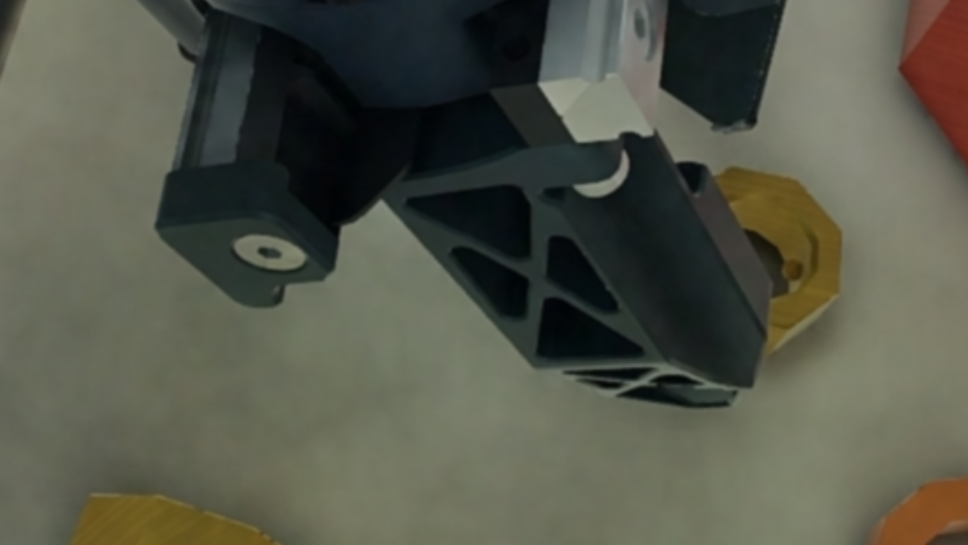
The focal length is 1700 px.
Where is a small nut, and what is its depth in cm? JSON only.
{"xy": [784, 227], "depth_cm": 23.6}
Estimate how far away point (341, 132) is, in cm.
14.6
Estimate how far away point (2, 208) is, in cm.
22.3
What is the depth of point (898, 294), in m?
0.24
